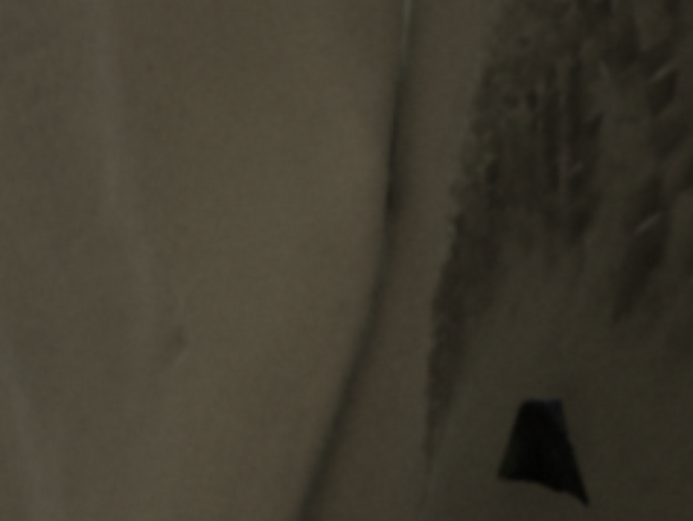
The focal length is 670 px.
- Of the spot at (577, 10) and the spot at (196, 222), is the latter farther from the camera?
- Yes.
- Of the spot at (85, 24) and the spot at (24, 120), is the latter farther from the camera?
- No.
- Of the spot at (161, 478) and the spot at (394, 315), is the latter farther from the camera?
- Yes.
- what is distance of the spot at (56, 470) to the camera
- 136 millimetres.
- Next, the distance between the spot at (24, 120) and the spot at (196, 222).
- 138 millimetres.
